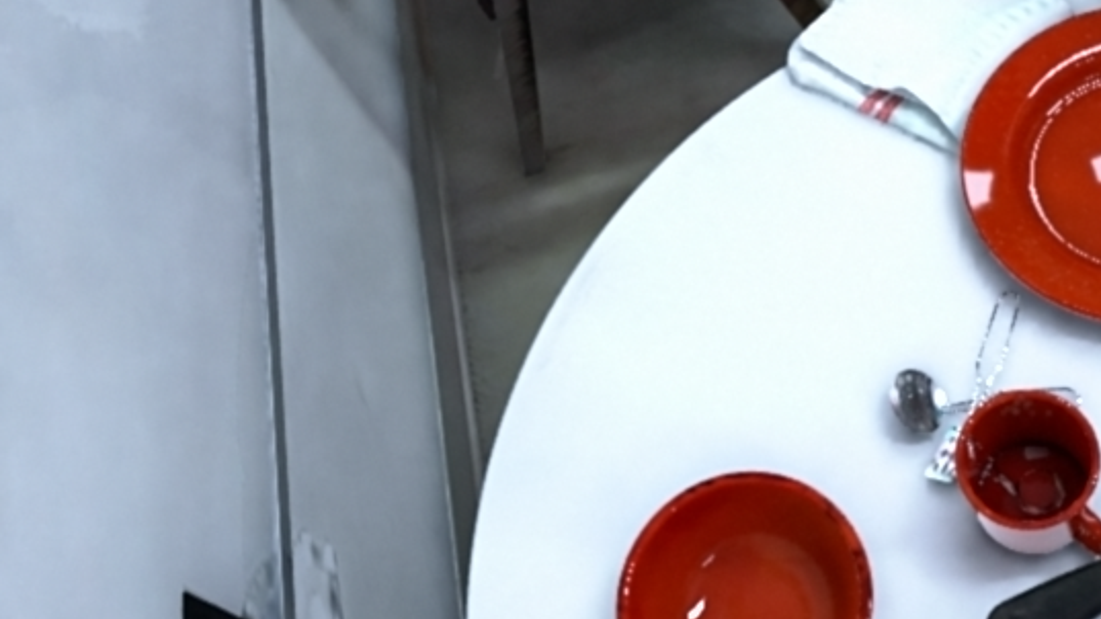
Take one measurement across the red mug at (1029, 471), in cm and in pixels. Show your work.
Physical size ≈ 11.2 cm
Edges: (1014, 389), (1045, 553)
Apparent size = sqrt((1045 - 1014)^2 + (553 - 389)^2) = 167 px
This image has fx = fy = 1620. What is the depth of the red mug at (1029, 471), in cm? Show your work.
Distance from the camera = focal length * physical size / apparent size = 1620 * 11.2 / 167 = 108.6 cm
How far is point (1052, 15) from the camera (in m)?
1.24
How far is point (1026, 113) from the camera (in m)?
1.20
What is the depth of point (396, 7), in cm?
221.4
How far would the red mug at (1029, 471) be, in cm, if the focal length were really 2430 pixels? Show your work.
Distance from the camera = focal length * physical size / apparent size = 2430 * 11.2 / 167 = 163.0 cm
